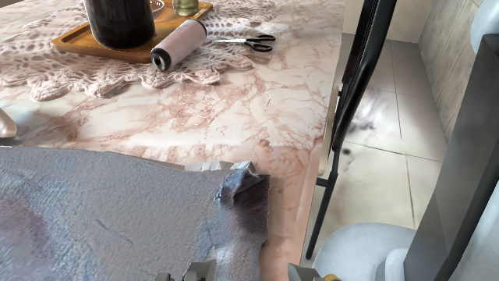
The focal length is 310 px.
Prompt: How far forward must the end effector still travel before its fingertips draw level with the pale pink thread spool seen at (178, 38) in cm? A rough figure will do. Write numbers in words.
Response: twenty-eight centimetres

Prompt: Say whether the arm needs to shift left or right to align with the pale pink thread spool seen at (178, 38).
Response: left

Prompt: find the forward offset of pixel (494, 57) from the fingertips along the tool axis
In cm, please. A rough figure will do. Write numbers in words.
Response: thirteen centimetres

